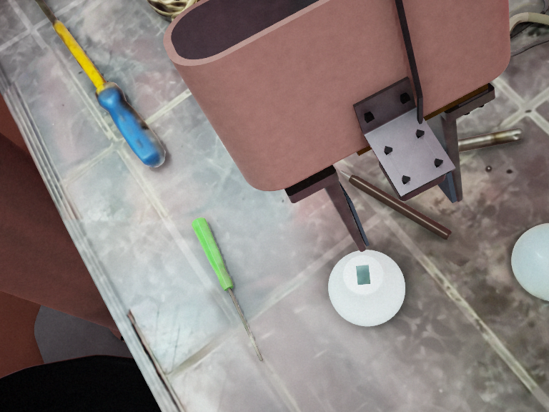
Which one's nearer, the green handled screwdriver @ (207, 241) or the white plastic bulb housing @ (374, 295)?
The white plastic bulb housing
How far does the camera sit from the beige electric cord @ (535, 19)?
Approximately 0.509 meters
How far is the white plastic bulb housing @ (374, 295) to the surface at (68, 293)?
Approximately 0.584 meters
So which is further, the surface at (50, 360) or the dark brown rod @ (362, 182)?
The surface at (50, 360)
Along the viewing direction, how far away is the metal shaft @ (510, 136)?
Approximately 0.478 meters
